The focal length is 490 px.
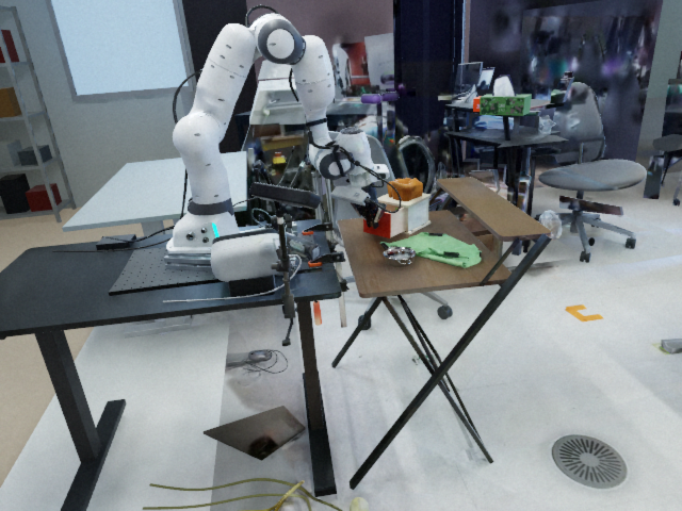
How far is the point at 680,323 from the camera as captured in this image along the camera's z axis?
7.774 feet

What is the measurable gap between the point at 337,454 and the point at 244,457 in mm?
338

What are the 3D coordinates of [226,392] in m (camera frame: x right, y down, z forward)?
(-0.496, 0.593, 2.125)

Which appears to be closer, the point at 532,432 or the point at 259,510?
the point at 259,510

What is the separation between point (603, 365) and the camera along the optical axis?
2.118 meters

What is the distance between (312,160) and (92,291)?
2.465ft

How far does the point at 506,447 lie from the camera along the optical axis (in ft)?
5.716

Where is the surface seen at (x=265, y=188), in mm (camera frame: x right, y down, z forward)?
(-156, -138, 1017)

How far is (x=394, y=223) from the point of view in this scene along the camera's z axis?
5.555ft

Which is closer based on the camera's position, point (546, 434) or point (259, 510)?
point (259, 510)

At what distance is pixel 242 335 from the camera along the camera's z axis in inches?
99.55

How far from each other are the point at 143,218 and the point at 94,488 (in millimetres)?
1022

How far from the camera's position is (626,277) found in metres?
2.822

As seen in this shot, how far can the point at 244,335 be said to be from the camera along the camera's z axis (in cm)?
252.7

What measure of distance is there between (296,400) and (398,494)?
1.989ft

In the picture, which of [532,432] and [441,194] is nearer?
[532,432]

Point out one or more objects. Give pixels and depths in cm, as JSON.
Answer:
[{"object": "green cloth", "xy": [467, 256], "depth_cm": 154.1}, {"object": "wooden box", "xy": [412, 219], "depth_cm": 175.1}]

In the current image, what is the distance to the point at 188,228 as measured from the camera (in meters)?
1.432
